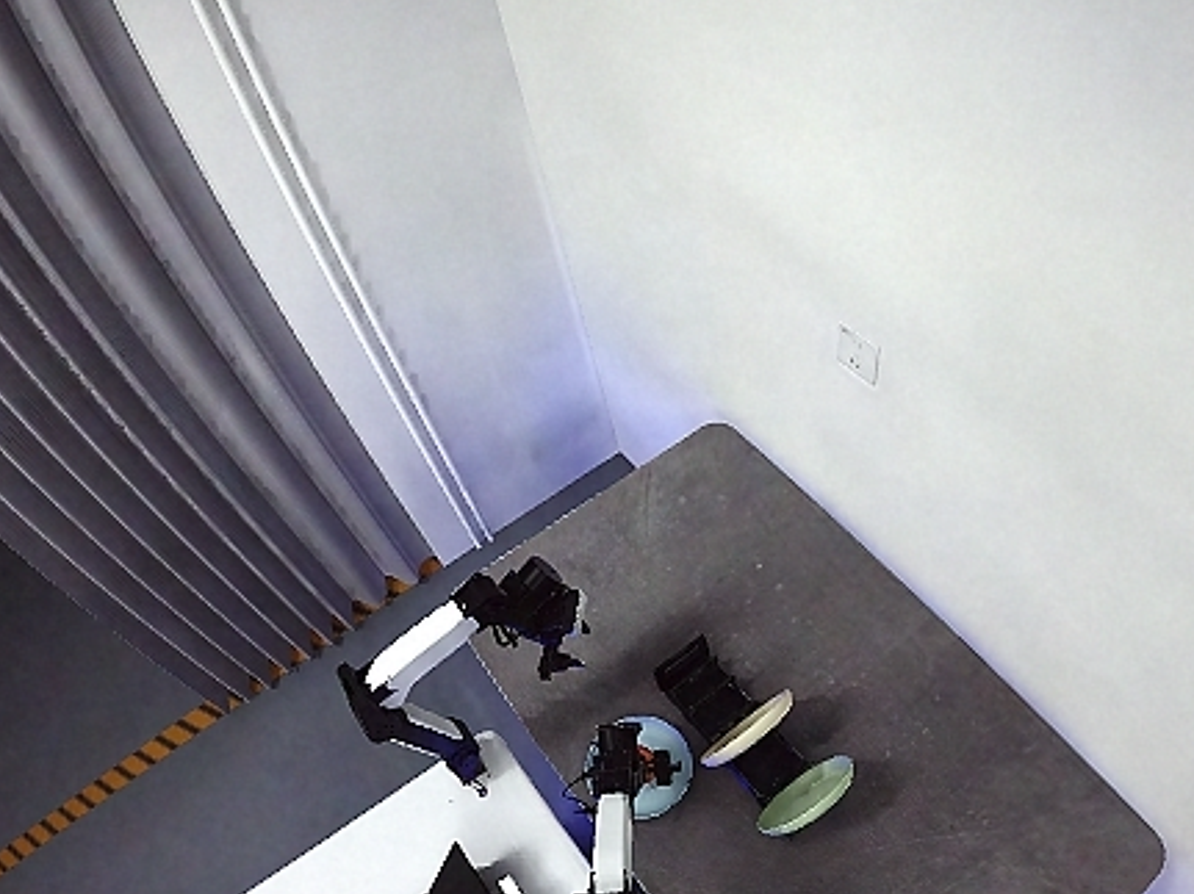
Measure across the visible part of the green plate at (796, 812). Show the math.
Physical size ≈ 18.9 cm
Opposite edges: (765, 832), (851, 761)
Apparent size = sqrt((851 - 765)^2 + (832 - 761)^2) = 112 px
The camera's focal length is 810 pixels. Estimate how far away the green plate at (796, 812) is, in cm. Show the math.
Distance = focal length * physical size / apparent size = 810 * 18.9 / 112 = 136.7 cm
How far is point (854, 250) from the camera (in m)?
1.105
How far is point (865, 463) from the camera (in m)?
1.447
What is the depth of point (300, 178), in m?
1.530
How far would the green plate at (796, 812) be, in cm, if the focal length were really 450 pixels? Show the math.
Distance = focal length * physical size / apparent size = 450 * 18.9 / 112 = 75.9 cm
